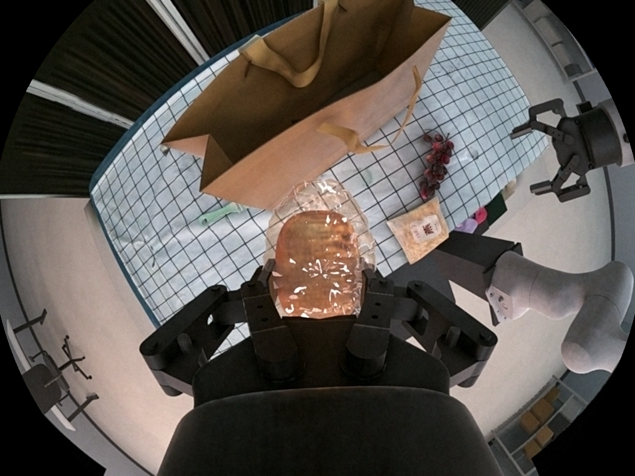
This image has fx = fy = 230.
The green brush near (x=225, y=209) has a depth from the camera of 456 mm.
The camera depth at pixel (x=260, y=56) is 195 mm.
From the camera, the brown paper bag near (x=339, y=93) is more distant than pixel (x=409, y=300) by 325 mm.
The camera depth at the snack bag near (x=428, y=220) is 440 mm.
